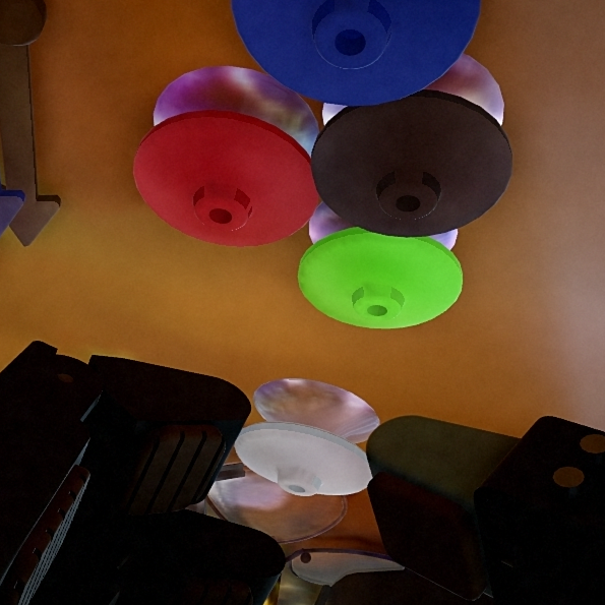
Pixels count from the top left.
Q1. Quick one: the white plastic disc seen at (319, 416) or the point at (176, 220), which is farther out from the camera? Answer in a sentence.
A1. Out of the point at (176, 220) and the white plastic disc seen at (319, 416), the one further from the camera is the white plastic disc seen at (319, 416).

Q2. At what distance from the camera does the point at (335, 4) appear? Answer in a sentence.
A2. The point at (335, 4) appears at a camera distance of 73 mm.

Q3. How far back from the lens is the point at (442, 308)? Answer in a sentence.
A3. Relative to the camera, the point at (442, 308) sits at a depth of 119 mm.

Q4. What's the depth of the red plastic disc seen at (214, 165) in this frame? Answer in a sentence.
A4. Measured from the camera, the red plastic disc seen at (214, 165) is 95 mm away.

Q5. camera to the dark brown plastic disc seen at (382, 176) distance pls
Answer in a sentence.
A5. The dark brown plastic disc seen at (382, 176) lies at roughly 93 mm from the camera.

